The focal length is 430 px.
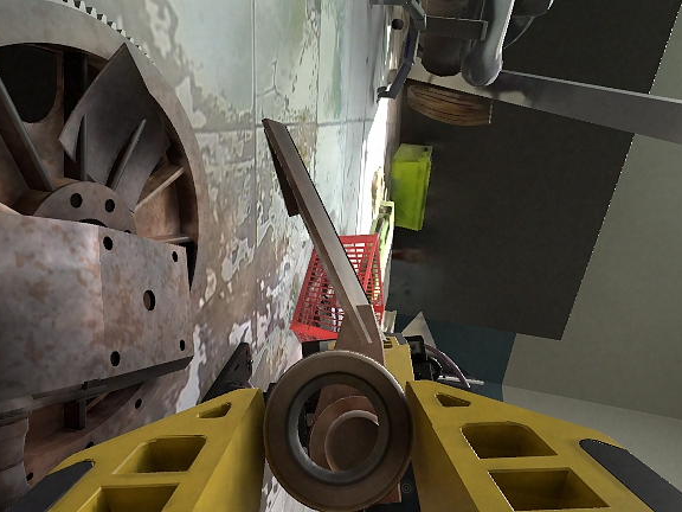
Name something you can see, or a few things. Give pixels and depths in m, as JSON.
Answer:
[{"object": "dark curved metal plate", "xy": [107, 108], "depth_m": 0.291}, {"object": "red plastic basket", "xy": [302, 331], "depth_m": 0.873}, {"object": "brown bushing", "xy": [355, 486], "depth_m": 0.079}]

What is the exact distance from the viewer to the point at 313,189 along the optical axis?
227 mm

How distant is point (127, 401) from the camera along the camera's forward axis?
342mm

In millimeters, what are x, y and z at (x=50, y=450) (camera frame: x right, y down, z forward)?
(-192, 128, 274)

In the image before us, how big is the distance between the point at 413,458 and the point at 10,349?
0.231 m

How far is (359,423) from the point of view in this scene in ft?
0.385

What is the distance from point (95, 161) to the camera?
0.295 metres

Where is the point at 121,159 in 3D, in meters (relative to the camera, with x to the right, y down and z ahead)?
(-0.165, -0.072, 0.314)

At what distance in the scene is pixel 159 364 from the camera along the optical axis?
329 mm

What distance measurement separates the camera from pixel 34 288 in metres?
0.236

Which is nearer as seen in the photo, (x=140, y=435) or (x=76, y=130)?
(x=140, y=435)

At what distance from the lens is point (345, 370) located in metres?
0.087

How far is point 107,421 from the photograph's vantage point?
1.054 feet

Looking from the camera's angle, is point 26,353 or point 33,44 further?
point 33,44

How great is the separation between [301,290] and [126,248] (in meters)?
0.626

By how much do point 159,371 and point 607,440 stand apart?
13.14 inches

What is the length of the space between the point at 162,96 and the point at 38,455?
0.878ft

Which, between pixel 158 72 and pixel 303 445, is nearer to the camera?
pixel 158 72
